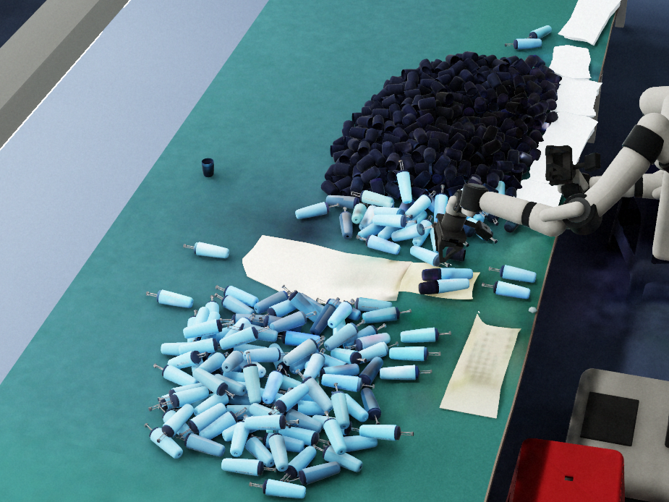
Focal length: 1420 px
[INFO] depth reading for the point at (565, 430): 4.4 m
[INFO] the point at (401, 315) compared to the point at (238, 138), nearer: the point at (401, 315)
[INFO] line length the cream label sheet at pixel (492, 357) to the point at (238, 138): 1.3 m
[INFO] the light blue cylinder at pixel (176, 297) camera depth: 3.7 m
[INFO] the cream label sheet at pixel (492, 357) z-depth: 3.5 m
[INFO] lens-to-point at (536, 51) distance: 4.8 m
